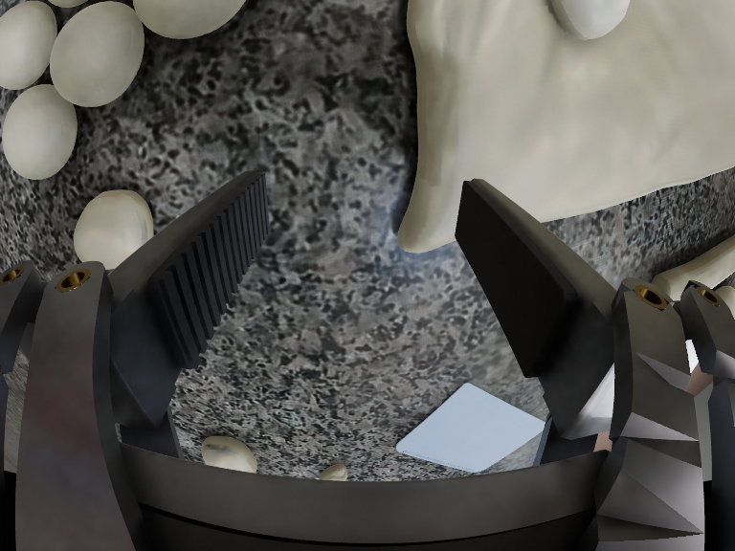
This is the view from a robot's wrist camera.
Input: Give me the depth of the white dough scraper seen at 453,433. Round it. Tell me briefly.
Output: Maybe 24 cm.
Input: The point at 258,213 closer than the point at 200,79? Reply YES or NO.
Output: YES
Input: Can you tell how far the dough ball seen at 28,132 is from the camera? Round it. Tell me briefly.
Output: 9 cm.
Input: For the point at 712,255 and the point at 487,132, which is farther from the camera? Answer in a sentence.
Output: The point at 712,255 is the farther one.
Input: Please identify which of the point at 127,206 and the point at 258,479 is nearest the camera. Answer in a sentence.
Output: Pretty sure it's the point at 258,479.
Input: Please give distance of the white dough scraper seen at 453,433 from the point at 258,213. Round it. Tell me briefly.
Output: About 23 cm.
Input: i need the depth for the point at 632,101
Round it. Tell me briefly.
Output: Somewhere near 11 cm.
